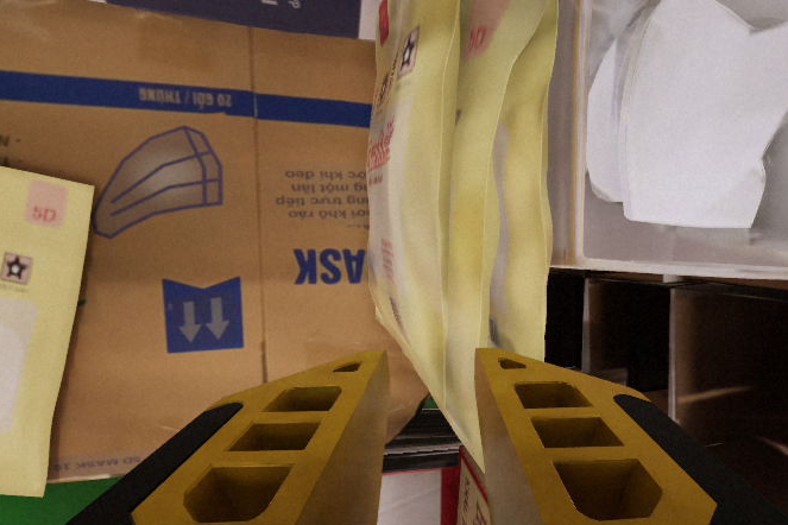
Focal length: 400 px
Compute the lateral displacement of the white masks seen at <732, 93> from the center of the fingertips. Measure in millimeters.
right 168 millimeters
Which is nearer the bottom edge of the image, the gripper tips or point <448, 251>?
the gripper tips
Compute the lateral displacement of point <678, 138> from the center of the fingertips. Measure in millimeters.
right 133 millimeters
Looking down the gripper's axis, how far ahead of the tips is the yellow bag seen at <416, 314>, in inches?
about 2.8 inches
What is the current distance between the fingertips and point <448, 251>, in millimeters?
about 83 millimeters
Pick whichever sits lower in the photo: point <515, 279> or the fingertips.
the fingertips
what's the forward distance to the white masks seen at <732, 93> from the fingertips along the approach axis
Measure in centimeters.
about 17.0 centimeters
